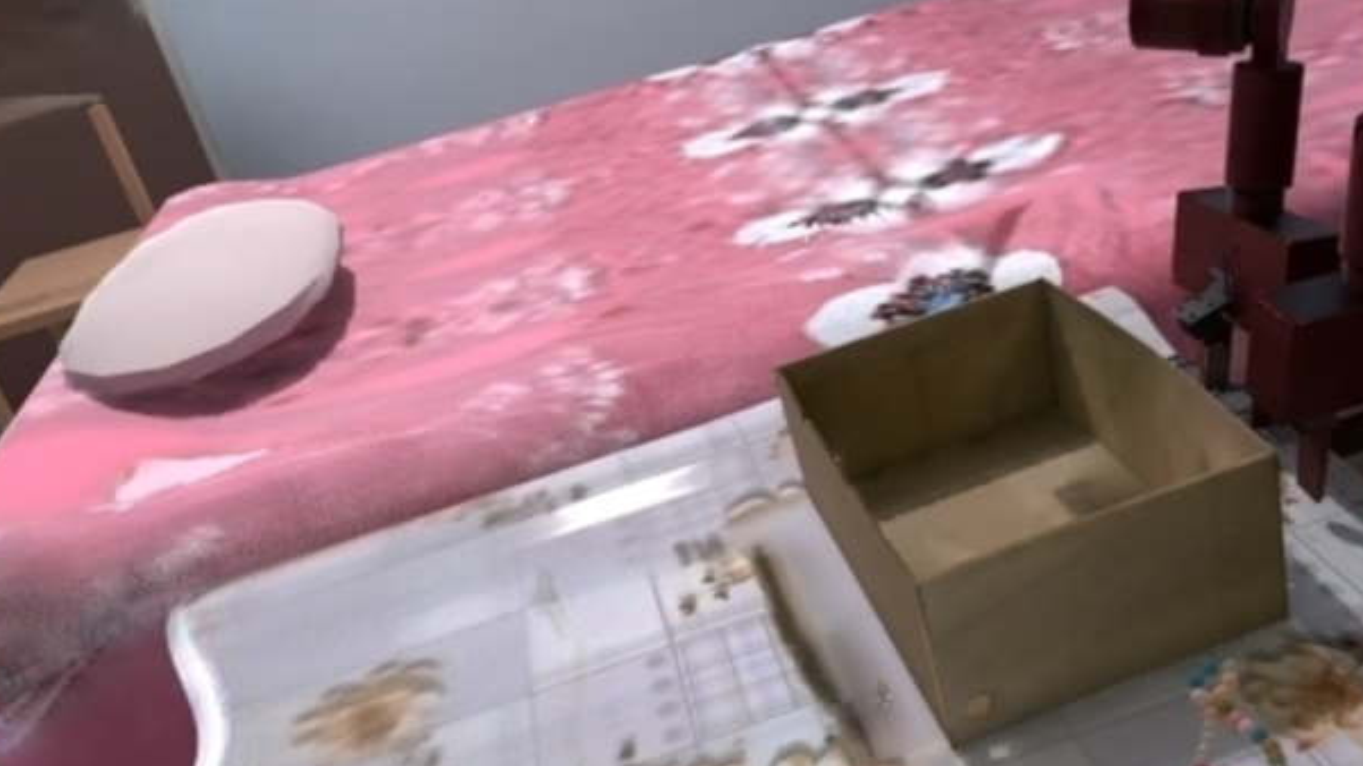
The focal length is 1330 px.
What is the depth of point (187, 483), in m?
1.236
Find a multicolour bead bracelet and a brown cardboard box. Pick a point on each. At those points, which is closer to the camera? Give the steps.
Multicolour bead bracelet: pixel (1212, 699), depth ≈ 75.2 cm
Brown cardboard box: pixel (987, 486), depth ≈ 100.9 cm
Comparison: 75.2 < 100.9
Answer: multicolour bead bracelet
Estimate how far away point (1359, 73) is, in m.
1.597
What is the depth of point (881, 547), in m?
0.793
